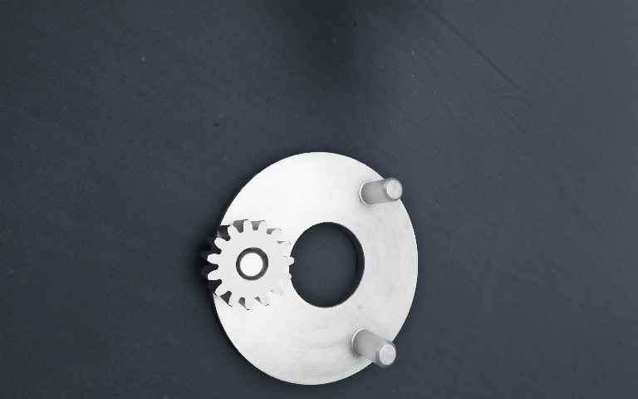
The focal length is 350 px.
the depth at the silver carrier plate @ x=321, y=180, in cm?
21.3
Which is at a greater distance from the camera, the point at x=353, y=286 or the point at x=48, y=311?
point at x=353, y=286
Is the metal gear @ x=244, y=235 less than 30 centimetres away from where the picture was taken?
yes
Report the depth value at the point at x=465, y=286. Use cm.
26.7
closest to cam between the point at x=70, y=393 and the point at x=507, y=263?
point at x=70, y=393
